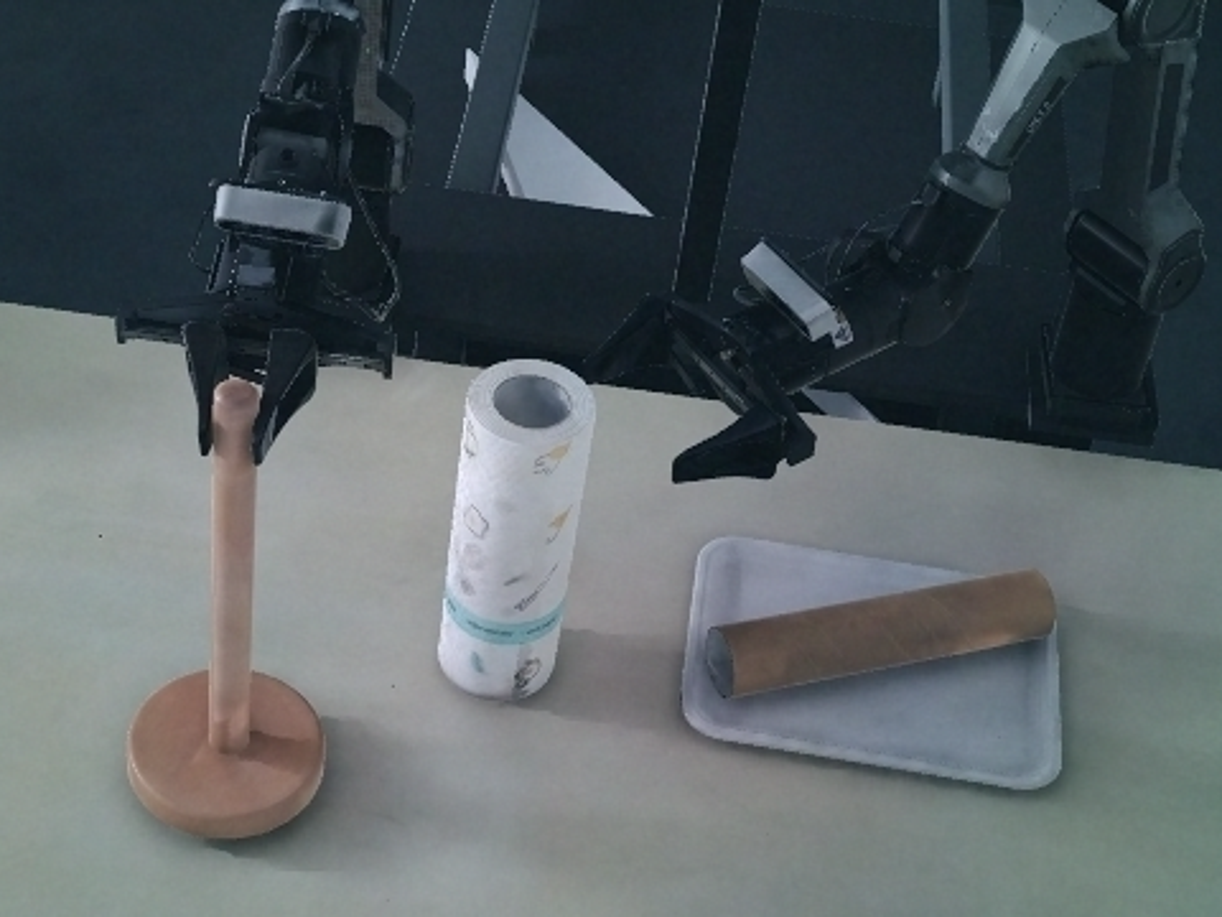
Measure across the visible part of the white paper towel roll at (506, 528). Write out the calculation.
Actual size: about 7.9 cm
Endpoints: (453, 522), (574, 537)
Size in pixels = sqrt((574 - 453)^2 + (537 - 522)^2) = 122 px
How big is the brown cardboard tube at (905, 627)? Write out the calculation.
Actual size: about 25.0 cm
Endpoints: (707, 664), (1053, 600)
Size in pixels = sqrt((1053 - 707)^2 + (664 - 600)^2) = 352 px
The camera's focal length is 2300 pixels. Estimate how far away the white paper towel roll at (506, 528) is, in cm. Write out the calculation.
Distance = focal length * actual size / size in pixels = 2300 * 7.9 / 122 = 148.9 cm
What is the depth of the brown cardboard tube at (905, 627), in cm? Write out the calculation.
Distance = focal length * actual size / size in pixels = 2300 * 25.0 / 352 = 163.4 cm
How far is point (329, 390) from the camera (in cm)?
180.5
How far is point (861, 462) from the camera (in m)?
1.788
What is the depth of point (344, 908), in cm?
144.5
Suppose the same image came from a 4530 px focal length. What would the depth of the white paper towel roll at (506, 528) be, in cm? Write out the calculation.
Distance = focal length * actual size / size in pixels = 4530 * 7.9 / 122 = 293.3 cm
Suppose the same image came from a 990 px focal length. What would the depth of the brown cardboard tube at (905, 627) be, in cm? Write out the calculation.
Distance = focal length * actual size / size in pixels = 990 * 25.0 / 352 = 70.3 cm
